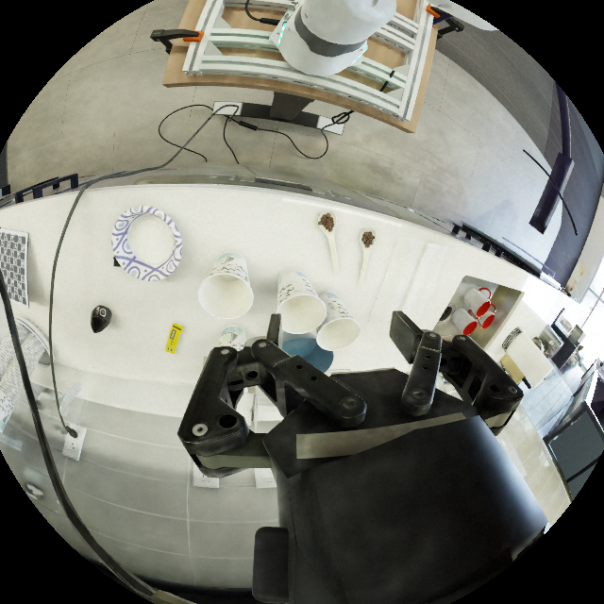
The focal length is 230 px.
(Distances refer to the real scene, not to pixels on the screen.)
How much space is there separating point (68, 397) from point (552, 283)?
2.33m

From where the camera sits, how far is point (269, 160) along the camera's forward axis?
3.393 feet

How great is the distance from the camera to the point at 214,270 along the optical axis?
13.54 inches

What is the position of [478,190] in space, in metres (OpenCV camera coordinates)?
(1.346, -0.855, 1.265)

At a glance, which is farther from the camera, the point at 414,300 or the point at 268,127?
the point at 268,127

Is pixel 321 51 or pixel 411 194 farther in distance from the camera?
pixel 411 194

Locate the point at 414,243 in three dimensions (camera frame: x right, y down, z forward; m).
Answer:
(0.258, -0.135, 0.476)

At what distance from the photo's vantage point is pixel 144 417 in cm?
52.7

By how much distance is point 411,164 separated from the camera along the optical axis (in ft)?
3.71

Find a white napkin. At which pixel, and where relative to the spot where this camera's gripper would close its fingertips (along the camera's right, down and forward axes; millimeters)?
[407, 268], offset (228, -93, 345)

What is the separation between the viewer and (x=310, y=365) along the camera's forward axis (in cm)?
9.0

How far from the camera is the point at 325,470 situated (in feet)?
0.13

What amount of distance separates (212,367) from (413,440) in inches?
3.32

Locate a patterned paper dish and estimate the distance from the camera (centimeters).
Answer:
(155, 250), 38.4 centimeters

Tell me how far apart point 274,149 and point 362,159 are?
491 millimetres

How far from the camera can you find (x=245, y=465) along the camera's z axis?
0.07 metres

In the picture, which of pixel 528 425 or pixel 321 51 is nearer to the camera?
pixel 321 51

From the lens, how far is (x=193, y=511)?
35.9cm

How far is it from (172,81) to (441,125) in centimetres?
149.5

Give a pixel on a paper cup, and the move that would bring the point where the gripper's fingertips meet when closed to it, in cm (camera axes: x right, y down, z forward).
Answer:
(304,318), offset (-2.1, 2.0, 27.5)
